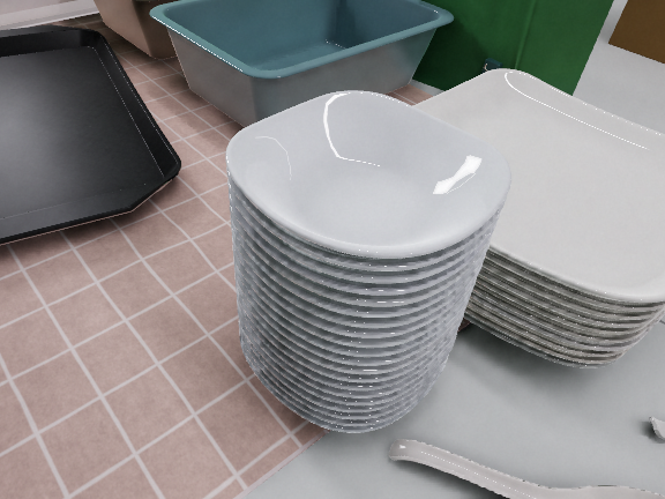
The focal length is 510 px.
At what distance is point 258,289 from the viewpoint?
0.843ft

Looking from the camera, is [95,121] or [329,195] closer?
[329,195]

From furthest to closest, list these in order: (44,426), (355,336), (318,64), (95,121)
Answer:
1. (95,121)
2. (318,64)
3. (44,426)
4. (355,336)

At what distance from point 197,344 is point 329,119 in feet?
0.591

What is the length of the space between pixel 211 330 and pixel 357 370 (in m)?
0.151

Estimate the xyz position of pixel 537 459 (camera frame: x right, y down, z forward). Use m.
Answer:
(0.125, 0.128, 0.319)

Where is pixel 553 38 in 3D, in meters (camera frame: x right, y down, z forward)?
(0.240, -0.230, 0.571)

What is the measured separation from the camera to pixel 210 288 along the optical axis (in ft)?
1.287

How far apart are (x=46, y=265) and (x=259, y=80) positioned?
0.821ft

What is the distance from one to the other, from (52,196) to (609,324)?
1.460ft

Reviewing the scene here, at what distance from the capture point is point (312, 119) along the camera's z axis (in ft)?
0.941

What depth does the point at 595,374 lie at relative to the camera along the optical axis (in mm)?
369

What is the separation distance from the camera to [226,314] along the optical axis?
14.77 inches

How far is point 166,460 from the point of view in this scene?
0.293 meters

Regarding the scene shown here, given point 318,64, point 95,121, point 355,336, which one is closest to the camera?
point 355,336

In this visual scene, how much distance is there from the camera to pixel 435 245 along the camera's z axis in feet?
0.678

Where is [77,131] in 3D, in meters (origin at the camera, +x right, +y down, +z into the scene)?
(-0.271, -0.126, 0.528)

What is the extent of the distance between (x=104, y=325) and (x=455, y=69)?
521 mm

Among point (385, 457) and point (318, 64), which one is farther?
point (318, 64)

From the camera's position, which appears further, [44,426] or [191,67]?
[191,67]

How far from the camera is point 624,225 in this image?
36.8 cm

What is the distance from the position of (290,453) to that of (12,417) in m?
0.172

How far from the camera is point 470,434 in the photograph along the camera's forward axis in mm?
326
